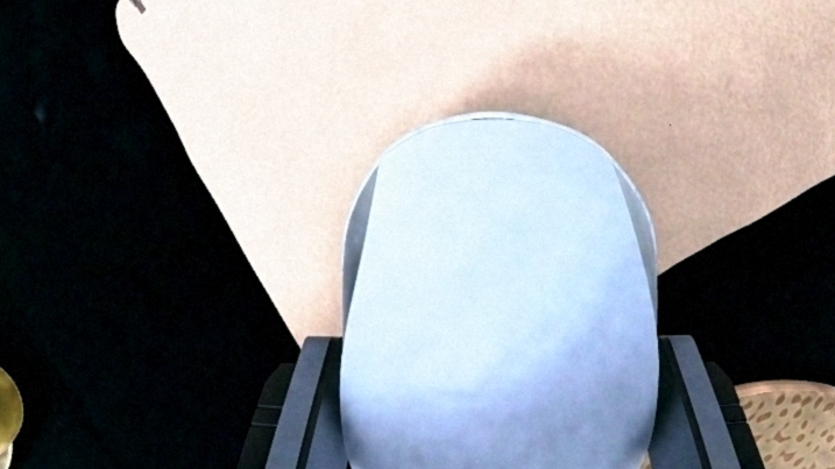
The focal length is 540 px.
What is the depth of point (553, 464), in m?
0.084
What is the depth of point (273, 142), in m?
0.133
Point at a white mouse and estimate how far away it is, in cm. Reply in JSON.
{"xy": [479, 402], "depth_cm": 7.6}
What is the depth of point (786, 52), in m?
0.128
